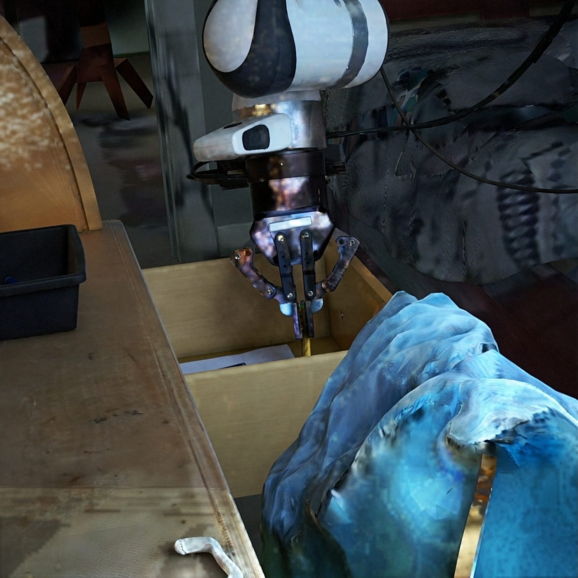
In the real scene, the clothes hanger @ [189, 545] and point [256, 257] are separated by 73.9 cm, point to point.
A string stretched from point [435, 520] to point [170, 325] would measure 75.2 cm.
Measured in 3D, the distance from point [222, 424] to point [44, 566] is 41.8 cm.
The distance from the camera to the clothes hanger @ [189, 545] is 76.7 cm.
